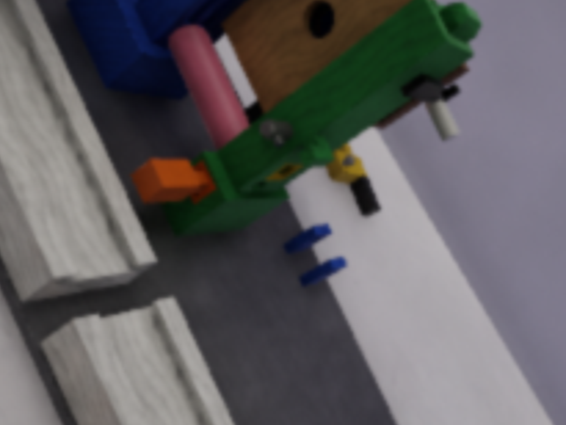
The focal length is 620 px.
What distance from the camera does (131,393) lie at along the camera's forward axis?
0.274 m

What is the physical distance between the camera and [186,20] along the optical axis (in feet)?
1.282

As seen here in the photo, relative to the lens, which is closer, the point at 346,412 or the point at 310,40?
the point at 310,40

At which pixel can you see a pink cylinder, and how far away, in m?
(189, 51), 0.383 m

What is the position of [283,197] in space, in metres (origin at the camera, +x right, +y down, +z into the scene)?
(0.003, -0.008, 0.399)

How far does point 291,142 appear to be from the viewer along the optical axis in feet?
1.119

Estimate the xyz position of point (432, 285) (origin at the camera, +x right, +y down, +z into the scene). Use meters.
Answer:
(0.156, 0.076, 0.621)

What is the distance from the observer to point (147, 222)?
371mm

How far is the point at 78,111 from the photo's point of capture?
0.340m

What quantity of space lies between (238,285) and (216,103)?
4.32 inches

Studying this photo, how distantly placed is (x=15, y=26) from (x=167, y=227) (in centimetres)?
12.1

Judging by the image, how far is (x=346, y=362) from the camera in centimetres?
43.6

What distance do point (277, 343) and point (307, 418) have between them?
0.167 feet

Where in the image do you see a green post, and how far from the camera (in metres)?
(404,59), 0.300 metres

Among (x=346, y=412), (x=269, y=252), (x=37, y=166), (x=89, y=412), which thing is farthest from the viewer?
(x=269, y=252)

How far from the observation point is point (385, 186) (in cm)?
65.2

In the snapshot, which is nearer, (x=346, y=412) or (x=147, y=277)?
(x=147, y=277)

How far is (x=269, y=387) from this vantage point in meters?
0.370

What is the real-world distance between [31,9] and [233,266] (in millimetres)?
169
